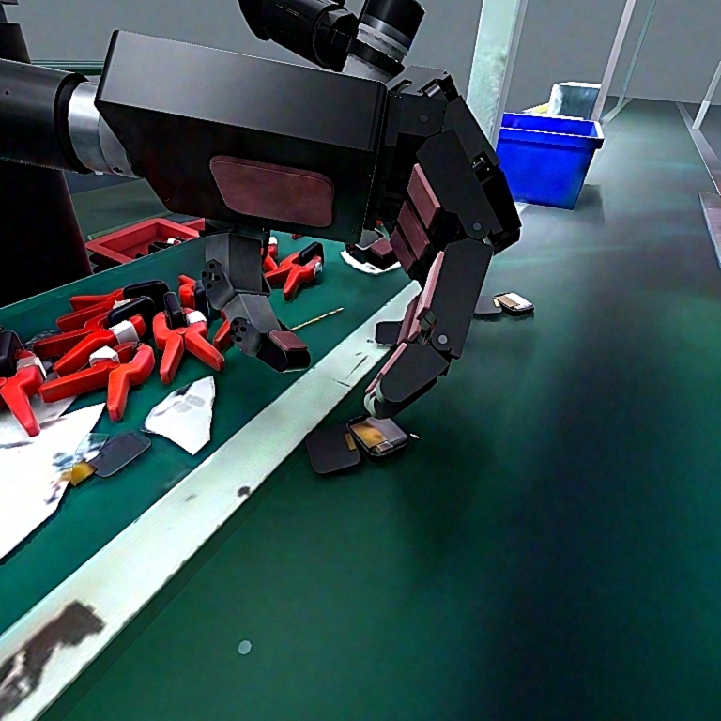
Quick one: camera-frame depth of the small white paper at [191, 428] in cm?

Around 31.4 cm.

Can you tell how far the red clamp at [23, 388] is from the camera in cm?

About 32.0 cm.

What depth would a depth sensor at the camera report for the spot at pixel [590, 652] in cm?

Estimated at 21.5 cm.

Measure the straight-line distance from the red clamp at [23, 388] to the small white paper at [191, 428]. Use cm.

roughly 12.4 cm

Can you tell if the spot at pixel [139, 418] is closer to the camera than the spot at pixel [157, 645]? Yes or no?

No

